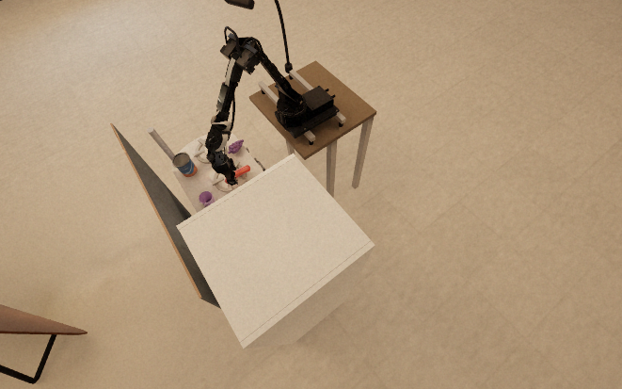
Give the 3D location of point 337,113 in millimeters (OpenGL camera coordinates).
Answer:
(98, 301, -1024)

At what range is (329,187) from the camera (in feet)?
4.454

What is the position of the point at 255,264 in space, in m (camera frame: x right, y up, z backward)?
(-0.110, -0.138, -0.541)

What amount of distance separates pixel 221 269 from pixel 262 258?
8.2 centimetres

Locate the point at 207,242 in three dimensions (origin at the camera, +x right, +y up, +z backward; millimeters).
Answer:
(-215, -100, -566)

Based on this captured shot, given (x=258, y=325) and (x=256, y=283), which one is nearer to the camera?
(x=258, y=325)

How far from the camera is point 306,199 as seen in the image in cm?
60.4

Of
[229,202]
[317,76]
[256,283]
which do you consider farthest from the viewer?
[317,76]

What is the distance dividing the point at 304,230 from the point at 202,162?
2.380 feet

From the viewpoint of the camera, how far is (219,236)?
571 millimetres

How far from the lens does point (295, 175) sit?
0.634 m

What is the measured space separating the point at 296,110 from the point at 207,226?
48.9cm

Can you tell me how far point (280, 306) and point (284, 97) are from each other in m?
0.663

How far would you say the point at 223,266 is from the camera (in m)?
0.542

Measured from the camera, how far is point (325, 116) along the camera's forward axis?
3.242 ft

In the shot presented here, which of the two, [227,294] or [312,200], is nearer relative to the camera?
[227,294]

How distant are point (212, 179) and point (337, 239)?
0.706 meters

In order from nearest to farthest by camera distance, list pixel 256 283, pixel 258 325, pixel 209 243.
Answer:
pixel 258 325 → pixel 256 283 → pixel 209 243

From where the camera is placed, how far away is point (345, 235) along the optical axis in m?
0.560

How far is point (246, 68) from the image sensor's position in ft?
2.111

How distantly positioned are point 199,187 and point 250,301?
2.243 feet

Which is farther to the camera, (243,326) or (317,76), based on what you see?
(317,76)

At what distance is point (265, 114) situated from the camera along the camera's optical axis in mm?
1100
